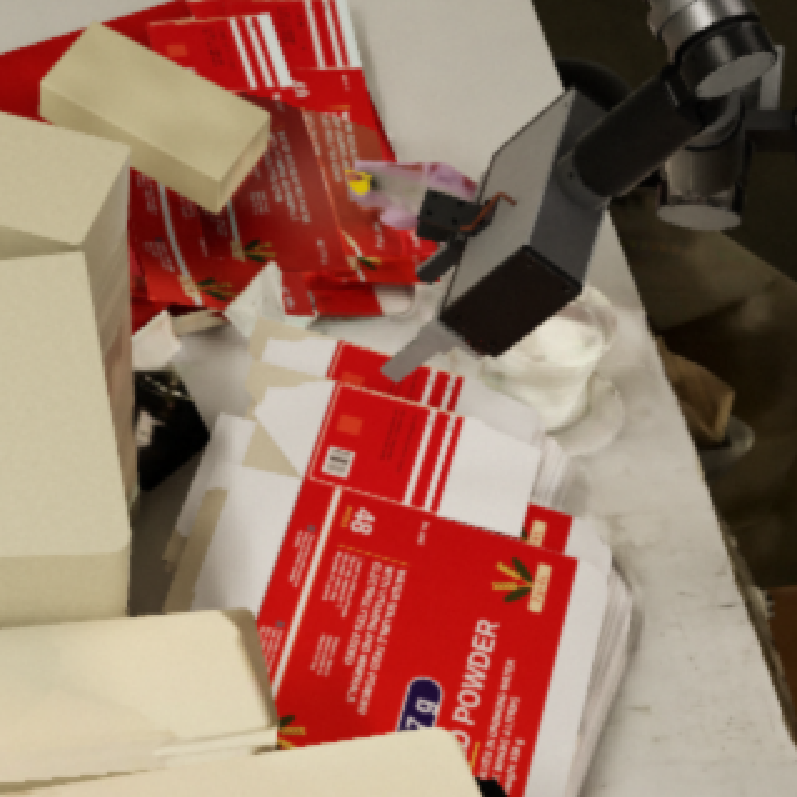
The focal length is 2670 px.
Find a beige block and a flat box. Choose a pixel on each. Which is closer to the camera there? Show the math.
Beige block: pixel (108, 71), depth ≈ 201.0 cm
Flat box: pixel (433, 393), depth ≈ 182.5 cm
Compare the depths: 182.5 < 201.0
Closer: flat box
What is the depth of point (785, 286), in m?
2.70
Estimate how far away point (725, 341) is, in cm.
269.0
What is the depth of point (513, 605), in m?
1.70
